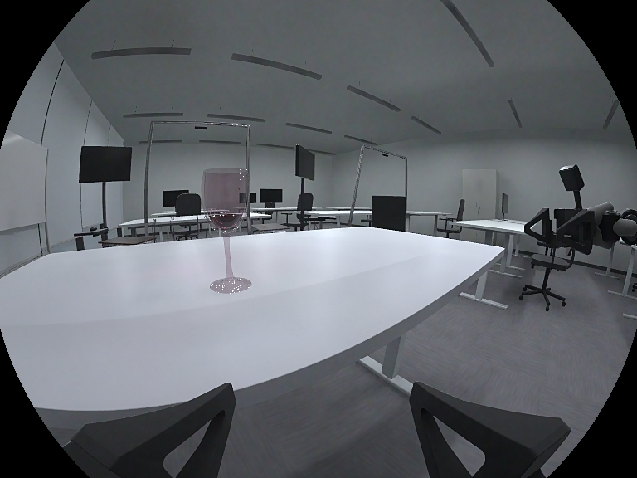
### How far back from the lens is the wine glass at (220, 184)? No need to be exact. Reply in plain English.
Seen from the camera, the wine glass at (220, 184) lies at a depth of 12 inches.

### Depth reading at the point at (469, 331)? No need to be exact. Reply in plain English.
The camera's distance to the point at (469, 331) comes out to 55 inches.

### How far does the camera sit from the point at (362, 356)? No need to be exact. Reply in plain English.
The depth of the point at (362, 356) is 9 inches.

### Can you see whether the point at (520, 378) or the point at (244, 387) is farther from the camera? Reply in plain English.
Measured from the camera, the farther of the point at (520, 378) and the point at (244, 387) is the point at (520, 378).

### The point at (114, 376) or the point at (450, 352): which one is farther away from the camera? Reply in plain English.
Comparing the point at (114, 376) with the point at (450, 352), the object at greater depth is the point at (450, 352).

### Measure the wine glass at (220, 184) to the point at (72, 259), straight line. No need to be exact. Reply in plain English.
In the real scene, the wine glass at (220, 184) and the point at (72, 259) are separated by 26 inches, point to point.

